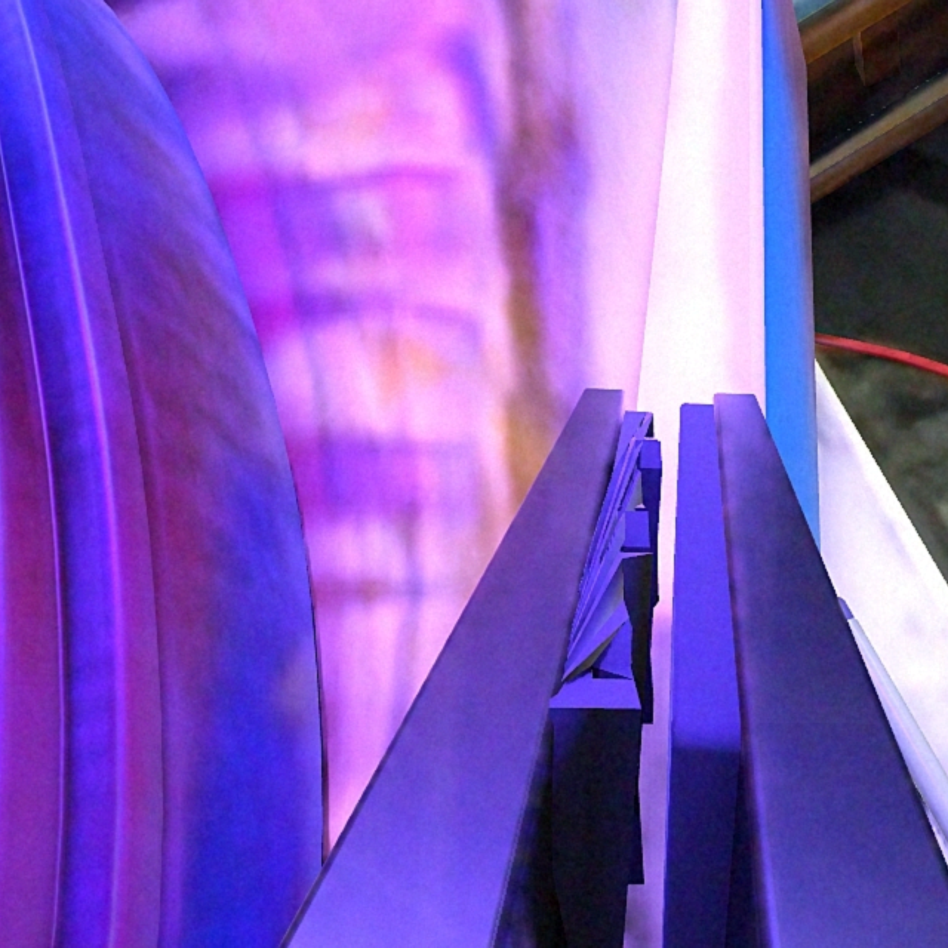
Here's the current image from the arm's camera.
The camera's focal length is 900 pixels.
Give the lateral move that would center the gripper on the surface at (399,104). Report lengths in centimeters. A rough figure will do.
I need to move sideways to line up with the surface at (399,104), and the move is 3 cm to the left.
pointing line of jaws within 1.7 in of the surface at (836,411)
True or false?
false
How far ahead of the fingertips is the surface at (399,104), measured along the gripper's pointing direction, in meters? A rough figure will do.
Along the tool axis, the surface at (399,104) sits beyond the tool tip by 0.02 m.
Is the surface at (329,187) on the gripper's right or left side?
Measured against the claw, the surface at (329,187) lies left.
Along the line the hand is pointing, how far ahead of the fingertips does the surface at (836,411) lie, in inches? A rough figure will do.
Looking down the gripper's axis, the fingertips are behind the surface at (836,411) by 7 in.
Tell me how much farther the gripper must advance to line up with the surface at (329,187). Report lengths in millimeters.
Projected onto the approach axis, the distance from the fingertips to the surface at (329,187) comes to 15 mm.
